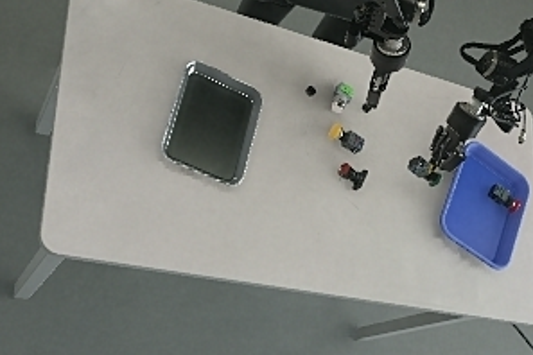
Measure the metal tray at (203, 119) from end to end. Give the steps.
Actual size ≈ 17.7 cm
Endpoints: (172, 110), (254, 135)
Size in the image = √((254 − 172)² + (135 − 110)²) = 86 px
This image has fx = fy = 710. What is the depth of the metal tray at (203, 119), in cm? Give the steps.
Depth = focal length × actual size / size in the image = 710 × 17.7 / 86 = 146.1 cm
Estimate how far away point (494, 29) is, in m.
3.045
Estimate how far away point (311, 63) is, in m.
1.619
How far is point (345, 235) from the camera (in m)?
1.561
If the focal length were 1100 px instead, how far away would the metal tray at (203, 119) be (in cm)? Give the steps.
Depth = focal length × actual size / size in the image = 1100 × 17.7 / 86 = 226.4 cm
